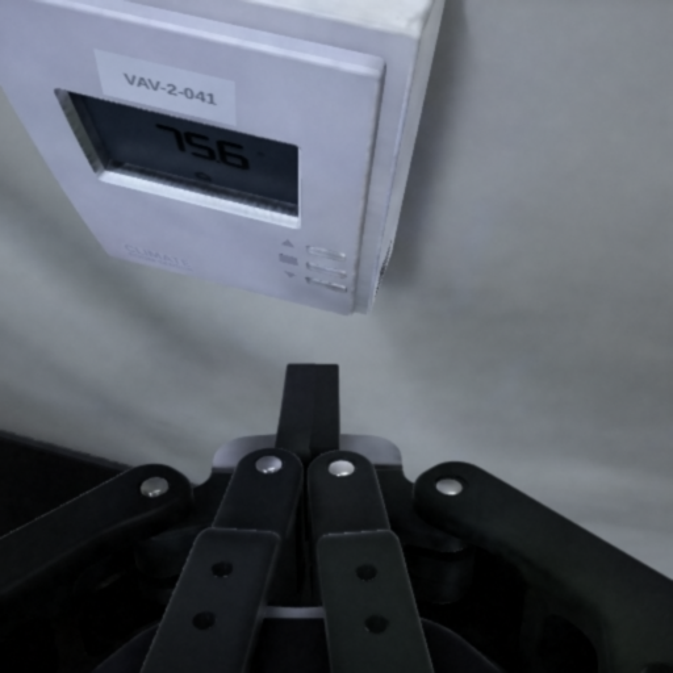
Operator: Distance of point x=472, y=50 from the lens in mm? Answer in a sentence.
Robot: It's roughly 142 mm from the lens.
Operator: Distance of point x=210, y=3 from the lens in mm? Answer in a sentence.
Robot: It's roughly 120 mm from the lens.
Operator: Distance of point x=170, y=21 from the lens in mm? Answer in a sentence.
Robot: It's roughly 125 mm from the lens.
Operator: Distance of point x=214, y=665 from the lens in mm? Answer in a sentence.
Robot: It's roughly 89 mm from the lens.
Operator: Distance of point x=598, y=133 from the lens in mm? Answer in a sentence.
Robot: It's roughly 154 mm from the lens.
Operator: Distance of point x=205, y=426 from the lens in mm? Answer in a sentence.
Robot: It's roughly 615 mm from the lens.
